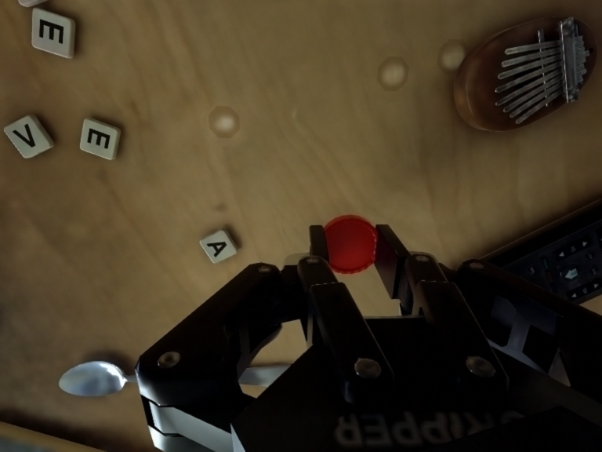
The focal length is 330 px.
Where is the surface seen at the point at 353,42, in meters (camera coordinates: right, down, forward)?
(0.028, -0.099, 0.179)

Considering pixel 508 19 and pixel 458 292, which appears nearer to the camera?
pixel 458 292

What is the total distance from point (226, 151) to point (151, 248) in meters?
0.082

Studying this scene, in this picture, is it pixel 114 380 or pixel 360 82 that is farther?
pixel 114 380

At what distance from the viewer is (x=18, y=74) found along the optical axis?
17.8cm

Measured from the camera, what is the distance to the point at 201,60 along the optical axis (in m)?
0.179

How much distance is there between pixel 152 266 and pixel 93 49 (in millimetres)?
129

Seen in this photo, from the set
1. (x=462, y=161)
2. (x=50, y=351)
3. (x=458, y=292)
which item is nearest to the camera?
(x=458, y=292)

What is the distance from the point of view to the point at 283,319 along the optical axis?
12.4 centimetres

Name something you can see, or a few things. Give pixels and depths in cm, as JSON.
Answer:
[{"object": "metal utensil", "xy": [98, 377], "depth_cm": 24.8}, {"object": "kalimba", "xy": [491, 100], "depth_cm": 17.7}, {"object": "letter tile", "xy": [222, 247], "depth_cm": 21.4}]

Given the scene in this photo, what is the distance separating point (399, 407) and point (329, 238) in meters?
0.102

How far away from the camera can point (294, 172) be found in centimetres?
20.3

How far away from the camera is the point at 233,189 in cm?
20.5

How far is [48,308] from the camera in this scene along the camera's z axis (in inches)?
9.01

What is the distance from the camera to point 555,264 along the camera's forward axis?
20.4cm

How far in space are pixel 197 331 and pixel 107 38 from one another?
0.170 metres

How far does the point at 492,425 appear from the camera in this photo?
0.067 meters

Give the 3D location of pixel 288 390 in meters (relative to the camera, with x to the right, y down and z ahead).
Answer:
(-0.003, 0.038, 0.077)
